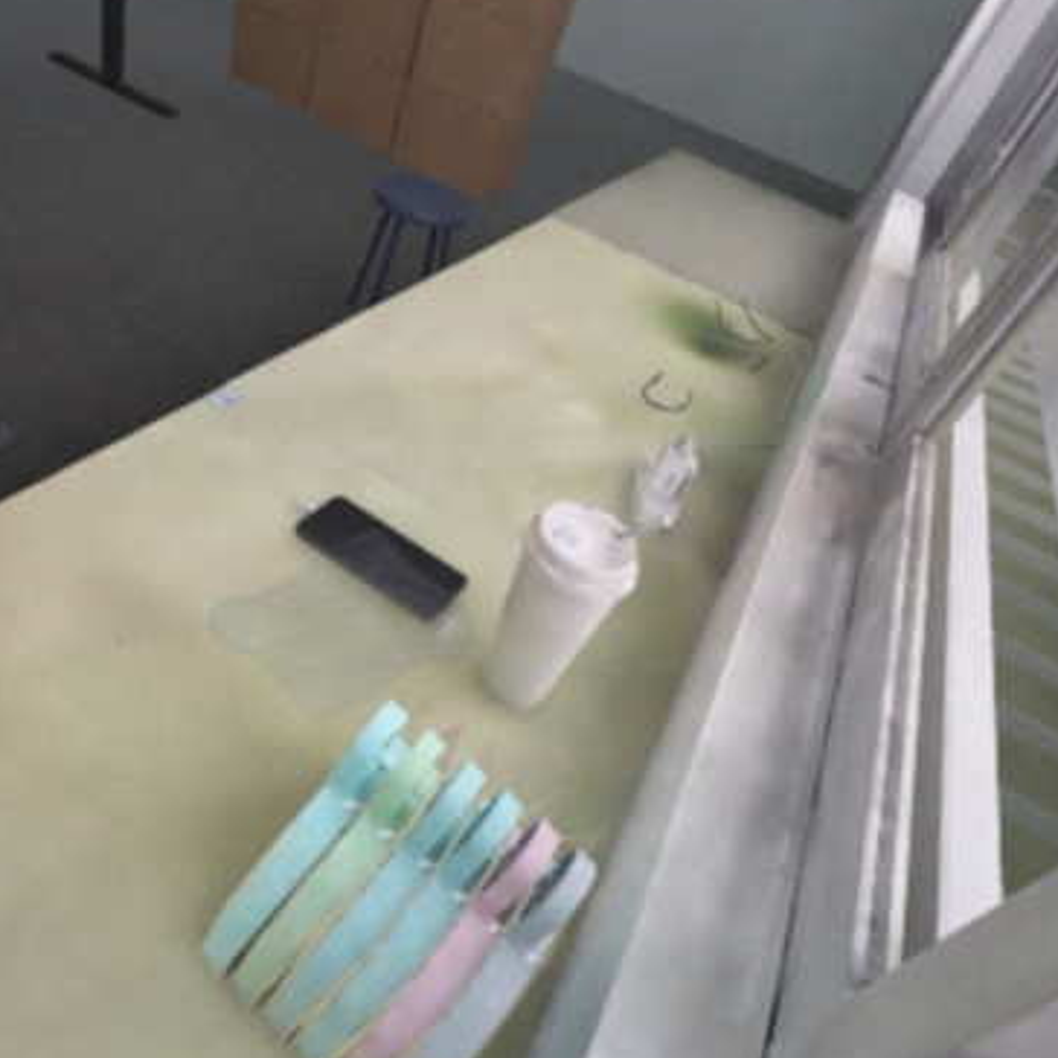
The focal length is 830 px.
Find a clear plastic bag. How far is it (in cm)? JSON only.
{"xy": [379, 603], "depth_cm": 75.0}
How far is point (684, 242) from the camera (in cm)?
180.1
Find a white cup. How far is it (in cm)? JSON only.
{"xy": [539, 623], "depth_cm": 63.4}
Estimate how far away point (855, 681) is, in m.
0.604
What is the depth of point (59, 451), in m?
1.881
